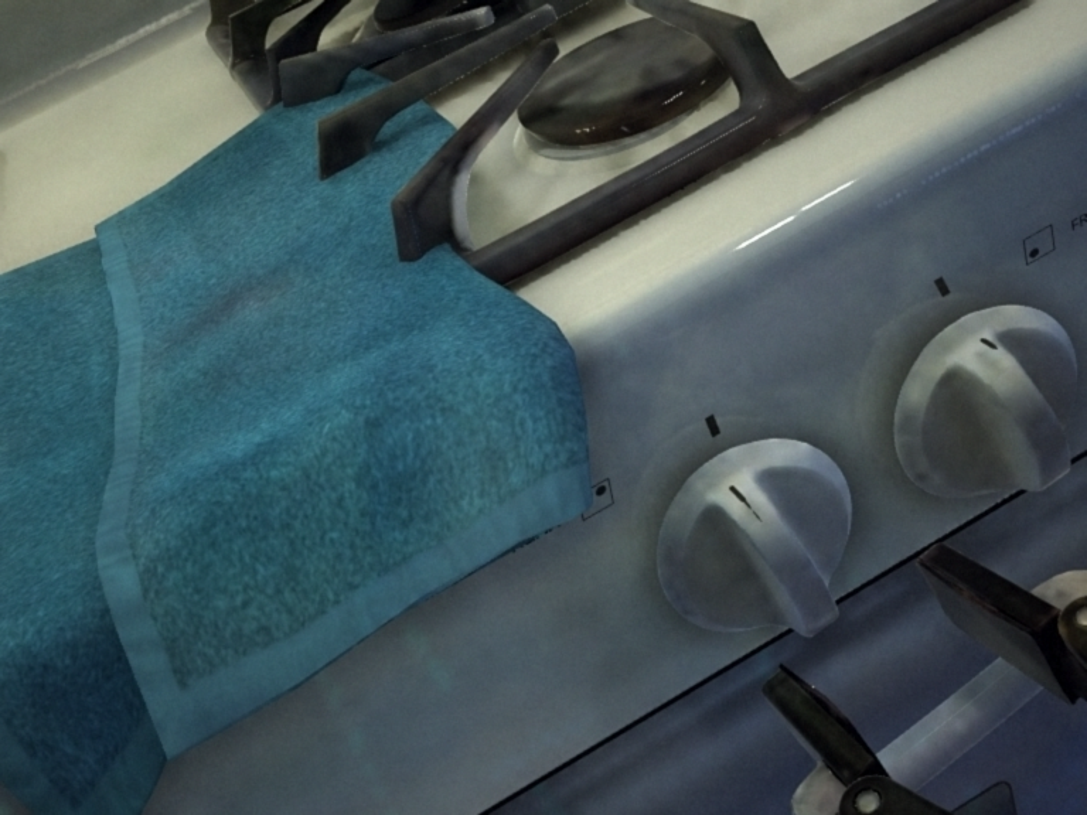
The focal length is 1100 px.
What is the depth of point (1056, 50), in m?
0.30
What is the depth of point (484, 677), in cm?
29.9
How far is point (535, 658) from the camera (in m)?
0.30
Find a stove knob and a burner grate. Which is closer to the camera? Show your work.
Stove knob: at (777, 521), depth ≈ 27.5 cm
Burner grate: at (858, 65), depth ≈ 32.7 cm
Compare the depths: 27.5 < 32.7
Closer: stove knob
